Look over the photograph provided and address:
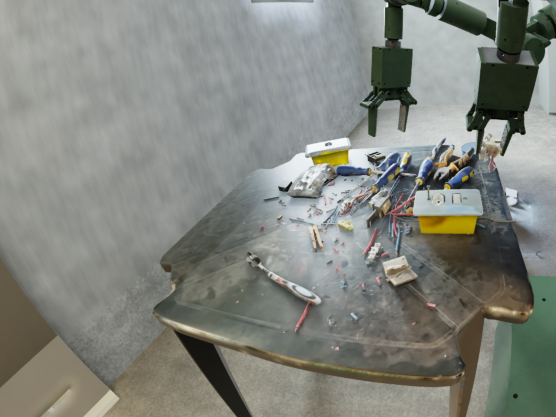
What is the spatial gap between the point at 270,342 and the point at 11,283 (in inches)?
37.37

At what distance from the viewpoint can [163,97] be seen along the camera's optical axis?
1.316 meters

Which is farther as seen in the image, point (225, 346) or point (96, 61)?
point (96, 61)

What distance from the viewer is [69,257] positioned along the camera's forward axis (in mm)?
1007

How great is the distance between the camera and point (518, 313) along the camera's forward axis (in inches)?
11.91

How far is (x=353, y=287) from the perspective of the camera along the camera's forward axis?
1.448ft

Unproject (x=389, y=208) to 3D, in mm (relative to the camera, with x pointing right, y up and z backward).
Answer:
(216, -2, -587)

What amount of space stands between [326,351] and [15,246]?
3.489ft

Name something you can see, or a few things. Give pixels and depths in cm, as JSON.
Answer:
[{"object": "broken off-white bracket", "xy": [396, 272], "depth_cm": 43.0}, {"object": "white cover plate", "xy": [473, 203], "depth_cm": 43.8}, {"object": "yellow electrical box", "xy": [448, 223], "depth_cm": 46.2}]

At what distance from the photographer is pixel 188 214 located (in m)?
1.505

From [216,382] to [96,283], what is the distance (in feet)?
2.399

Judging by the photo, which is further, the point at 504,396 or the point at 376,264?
the point at 504,396

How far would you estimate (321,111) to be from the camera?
2.624 metres

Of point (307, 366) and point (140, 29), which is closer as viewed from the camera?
point (307, 366)

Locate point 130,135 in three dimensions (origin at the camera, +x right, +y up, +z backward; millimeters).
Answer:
(-615, 295, -1198)

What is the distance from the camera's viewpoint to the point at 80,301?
1.041m

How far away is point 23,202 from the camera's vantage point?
0.845 metres

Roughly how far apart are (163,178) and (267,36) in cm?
124.1
